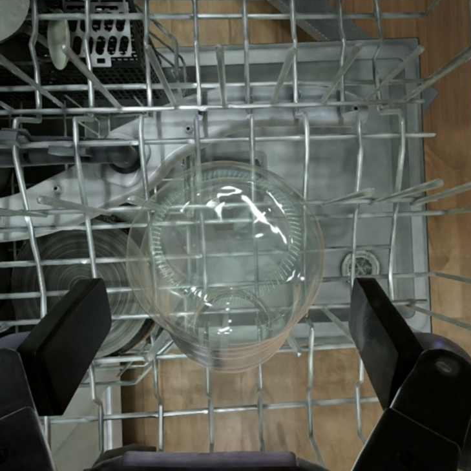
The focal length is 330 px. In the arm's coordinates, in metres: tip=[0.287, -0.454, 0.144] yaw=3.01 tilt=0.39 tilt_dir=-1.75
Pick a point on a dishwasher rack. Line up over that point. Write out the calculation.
Dishwasher rack: at (176, 67)
Where the gripper would land: (235, 259)
Offset right in the picture ≈ -0.084 m
Offset up in the picture ≈ 0.241 m
Picture right, in the arm's axes = (cos(yaw), sin(yaw)) = (cos(3.01), sin(3.01)) = (-0.991, 0.131)
Picture up, in the arm's axes = (-sin(yaw), cos(yaw)) = (-0.131, -0.991)
Move = offset right × picture right + offset up × picture up = -0.084 × (-0.991, 0.131) + 0.241 × (-0.131, -0.991) = (0.052, -0.250) m
Goal = tip + move = (0.287, -0.454) + (0.052, -0.250) = (0.339, -0.704) m
Length of the move = √(0.052² + (-0.250)²) = 0.255 m
Lined up already (within 0.02 m)? 0.255 ≥ 0.02, so no
